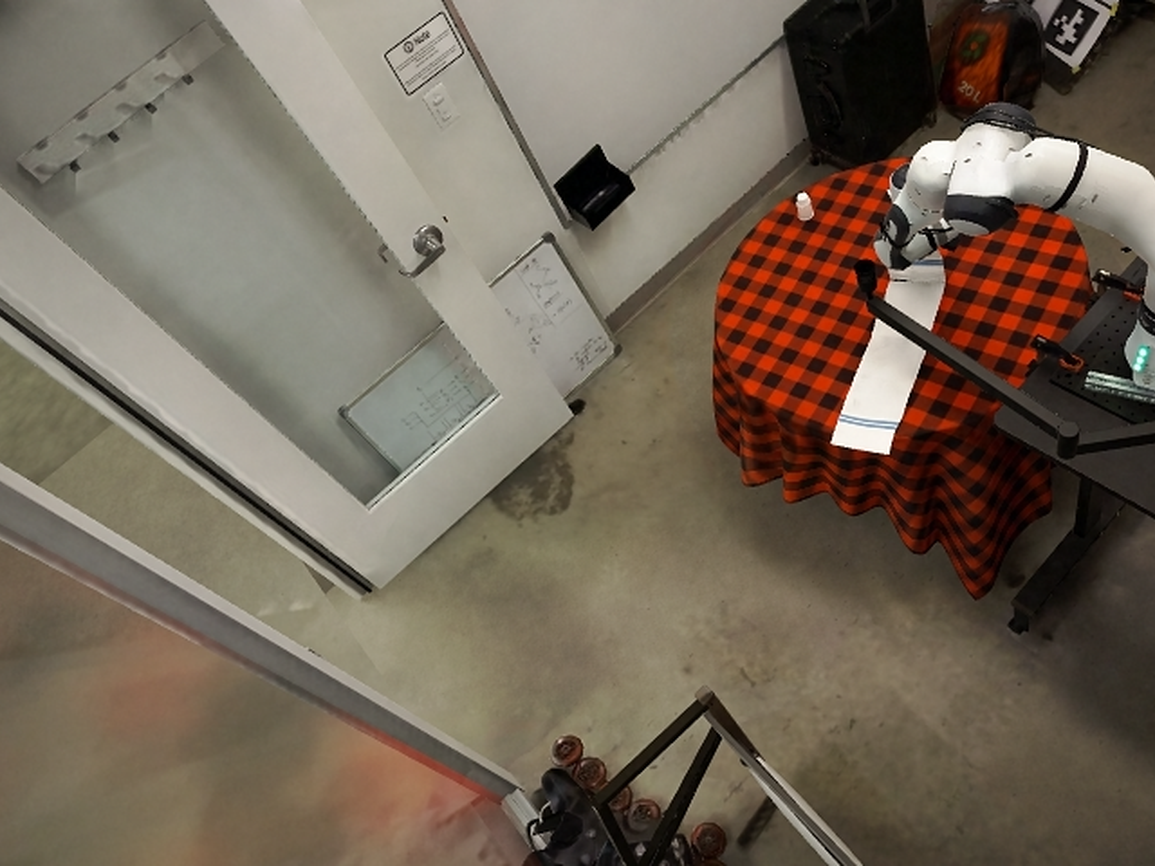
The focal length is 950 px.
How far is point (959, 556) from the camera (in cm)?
250.6
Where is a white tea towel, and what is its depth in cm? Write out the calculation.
Position in the image: (892, 365)
Opposite edges: (853, 381), (907, 400)
Size in pixels = √((907 - 853)² + (400 - 381)²) = 57 px
Physical size ≈ 13.8 cm
Distance from the camera = focal length · physical size / size in pixels = 950 · 13.8 / 57 = 230.0 cm
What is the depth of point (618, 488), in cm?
324.4
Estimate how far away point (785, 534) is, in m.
2.951
